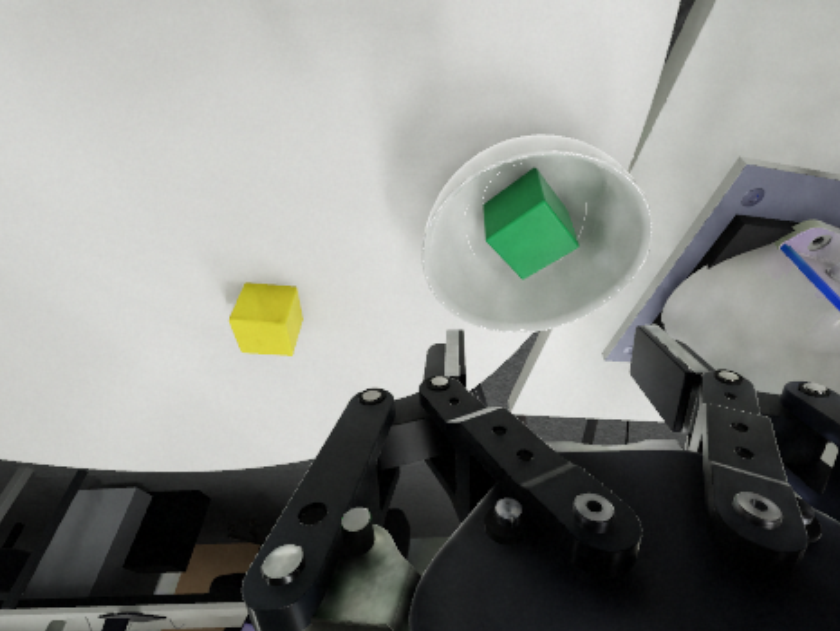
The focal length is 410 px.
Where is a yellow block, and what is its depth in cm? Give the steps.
Pixel: (261, 315)
Endpoints: (229, 316), (301, 322)
Span in pixels = sqrt((301 - 229)^2 + (322 - 316)^2) = 72 px
True span ≈ 6.5 cm
Depth = focal length * true span / span in pixels = 410 * 6.5 / 72 = 37.0 cm
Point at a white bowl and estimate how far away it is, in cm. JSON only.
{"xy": [607, 228], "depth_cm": 31.5}
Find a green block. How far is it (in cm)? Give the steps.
Pixel: (544, 225)
Endpoints: (502, 191), (553, 262)
Span in pixels = sqrt((553 - 502)^2 + (262 - 191)^2) = 87 px
True span ≈ 6.6 cm
Depth = focal length * true span / span in pixels = 410 * 6.6 / 87 = 31.1 cm
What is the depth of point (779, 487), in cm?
7.1
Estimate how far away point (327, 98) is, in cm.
27.6
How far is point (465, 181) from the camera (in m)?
0.24
